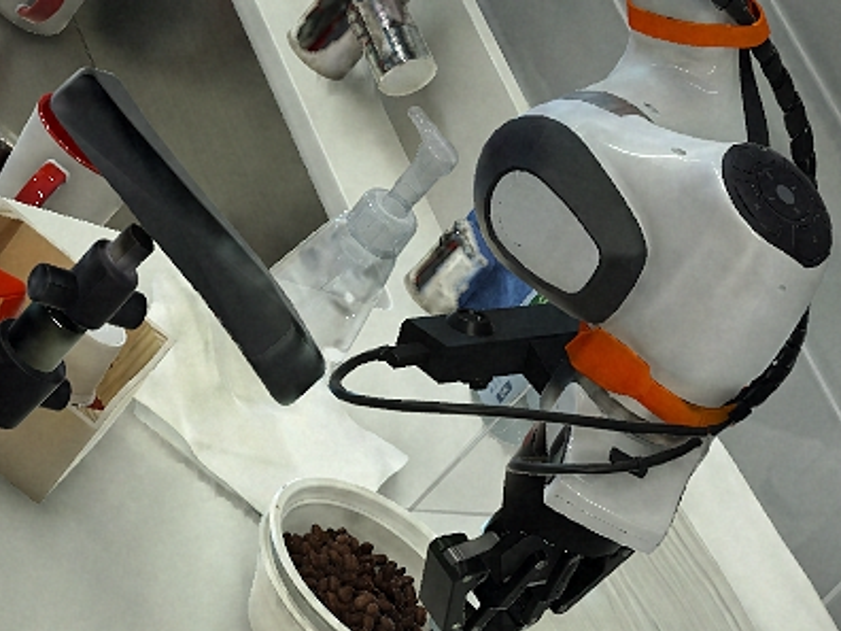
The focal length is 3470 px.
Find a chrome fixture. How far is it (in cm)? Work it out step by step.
Position in the image: (406, 69)
Endpoints: (365, 56), (419, 29)
Size in pixels = √((419 - 365)² + (56 - 29)²) = 60 px
True size ≈ 4.2 cm
Depth = focal length × true size / size in pixels = 3470 × 4.2 / 60 = 242.9 cm
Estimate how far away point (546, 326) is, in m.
1.84
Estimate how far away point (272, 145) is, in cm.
247.1
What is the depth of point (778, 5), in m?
2.26
